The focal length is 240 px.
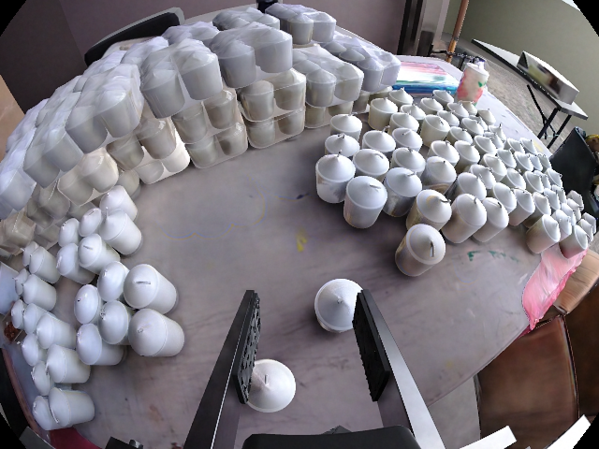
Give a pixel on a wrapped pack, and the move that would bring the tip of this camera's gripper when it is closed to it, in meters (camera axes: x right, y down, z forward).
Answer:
[238,55], offset (-0.060, -0.199, 0.060)

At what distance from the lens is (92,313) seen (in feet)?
0.486

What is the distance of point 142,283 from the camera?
0.527 ft

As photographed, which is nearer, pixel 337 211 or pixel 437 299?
pixel 437 299

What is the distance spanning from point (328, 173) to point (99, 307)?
24.4cm

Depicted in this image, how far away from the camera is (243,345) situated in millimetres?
83

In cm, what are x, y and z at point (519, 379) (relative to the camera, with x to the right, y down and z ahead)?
(39.0, 27.4, 23.9)

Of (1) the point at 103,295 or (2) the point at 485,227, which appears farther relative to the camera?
(2) the point at 485,227

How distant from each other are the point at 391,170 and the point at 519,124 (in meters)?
0.468

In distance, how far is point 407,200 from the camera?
21.1cm

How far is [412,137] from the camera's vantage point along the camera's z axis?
0.802 ft

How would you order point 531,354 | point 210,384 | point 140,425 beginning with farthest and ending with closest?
1. point 531,354
2. point 140,425
3. point 210,384

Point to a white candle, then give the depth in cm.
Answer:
[86,313], 14.6 cm

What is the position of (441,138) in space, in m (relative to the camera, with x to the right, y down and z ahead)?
(0.191, -0.116, 0.276)

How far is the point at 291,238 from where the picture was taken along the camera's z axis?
23.1 centimetres

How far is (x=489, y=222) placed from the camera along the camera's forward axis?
0.192 metres

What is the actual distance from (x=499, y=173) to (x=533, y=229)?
0.085 m

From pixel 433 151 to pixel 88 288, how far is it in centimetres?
38.7

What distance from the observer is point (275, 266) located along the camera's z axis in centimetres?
21.6
